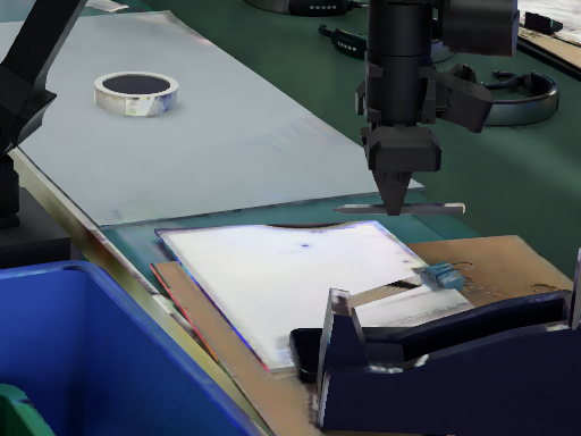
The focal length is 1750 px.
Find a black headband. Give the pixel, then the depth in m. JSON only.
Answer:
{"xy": [503, 117], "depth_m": 2.056}

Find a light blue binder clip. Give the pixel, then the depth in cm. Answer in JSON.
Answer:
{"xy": [438, 271], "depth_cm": 159.2}

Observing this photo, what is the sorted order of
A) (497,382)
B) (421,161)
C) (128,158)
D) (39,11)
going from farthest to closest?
(128,158) → (39,11) → (421,161) → (497,382)

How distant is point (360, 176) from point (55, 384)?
1.361 ft

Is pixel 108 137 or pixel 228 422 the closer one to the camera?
pixel 228 422

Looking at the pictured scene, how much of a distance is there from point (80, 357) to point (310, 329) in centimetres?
28.2

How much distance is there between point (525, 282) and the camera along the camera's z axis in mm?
1613

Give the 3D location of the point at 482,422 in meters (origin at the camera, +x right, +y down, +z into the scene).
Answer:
(0.145, 0.155, 1.321)

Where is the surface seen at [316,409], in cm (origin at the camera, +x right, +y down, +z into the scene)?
(2.0, 14.8, 135.6)

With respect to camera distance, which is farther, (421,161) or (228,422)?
(421,161)

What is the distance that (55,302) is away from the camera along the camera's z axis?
1606 mm

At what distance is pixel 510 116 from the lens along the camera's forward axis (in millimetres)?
2057

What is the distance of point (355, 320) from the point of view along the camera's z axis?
1.323 m

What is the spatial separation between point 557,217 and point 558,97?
346 millimetres

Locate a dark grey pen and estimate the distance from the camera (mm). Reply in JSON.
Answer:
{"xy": [439, 210], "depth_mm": 1595}

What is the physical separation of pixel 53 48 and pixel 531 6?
106.5 cm

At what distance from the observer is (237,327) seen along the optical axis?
1.474 m

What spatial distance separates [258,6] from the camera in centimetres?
249.2

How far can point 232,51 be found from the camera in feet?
7.521

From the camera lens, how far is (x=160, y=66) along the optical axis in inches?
85.79
